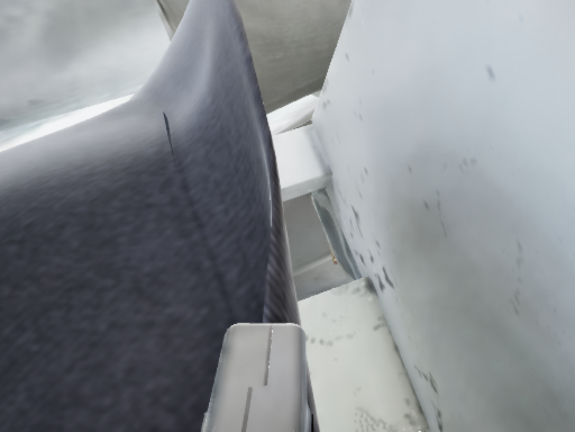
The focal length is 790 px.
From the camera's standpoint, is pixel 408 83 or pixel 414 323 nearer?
pixel 408 83

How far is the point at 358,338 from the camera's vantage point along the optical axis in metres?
0.415

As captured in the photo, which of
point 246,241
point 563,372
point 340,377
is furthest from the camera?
point 340,377

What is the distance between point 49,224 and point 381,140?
0.637ft

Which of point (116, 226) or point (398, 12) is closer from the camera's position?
point (116, 226)

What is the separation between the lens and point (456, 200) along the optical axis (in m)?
0.277

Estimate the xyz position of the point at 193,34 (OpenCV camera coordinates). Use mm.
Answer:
(-26, -49, 214)

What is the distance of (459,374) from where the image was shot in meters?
0.335

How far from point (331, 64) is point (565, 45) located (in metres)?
0.187

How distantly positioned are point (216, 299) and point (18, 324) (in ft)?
0.123

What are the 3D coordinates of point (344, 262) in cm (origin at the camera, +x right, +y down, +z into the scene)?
(5.8, 4.8, 80.4)

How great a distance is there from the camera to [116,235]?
0.513 feet

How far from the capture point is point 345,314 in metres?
0.418

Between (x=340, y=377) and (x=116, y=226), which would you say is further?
(x=340, y=377)

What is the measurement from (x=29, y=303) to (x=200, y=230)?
1.37 inches

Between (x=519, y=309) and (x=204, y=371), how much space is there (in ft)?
0.493

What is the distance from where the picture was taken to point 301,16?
47.9 centimetres

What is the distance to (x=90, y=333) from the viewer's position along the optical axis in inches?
5.70

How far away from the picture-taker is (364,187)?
14.86 inches

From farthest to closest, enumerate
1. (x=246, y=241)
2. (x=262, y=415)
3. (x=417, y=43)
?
(x=417, y=43), (x=246, y=241), (x=262, y=415)

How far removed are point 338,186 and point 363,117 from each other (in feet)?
0.270

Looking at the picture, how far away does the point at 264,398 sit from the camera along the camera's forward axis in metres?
0.092

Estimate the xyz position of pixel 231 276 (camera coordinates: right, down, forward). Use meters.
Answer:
(-0.010, 0.011, 0.144)
